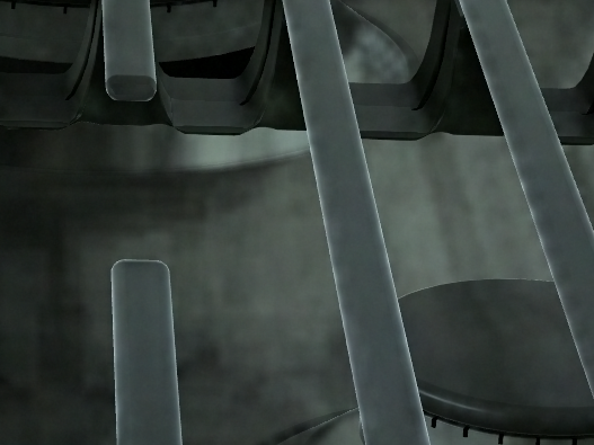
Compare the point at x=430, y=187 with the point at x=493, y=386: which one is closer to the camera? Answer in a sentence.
I'd say the point at x=493, y=386.
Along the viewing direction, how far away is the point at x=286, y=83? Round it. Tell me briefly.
27 inches.
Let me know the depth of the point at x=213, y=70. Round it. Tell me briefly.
About 31 inches from the camera.
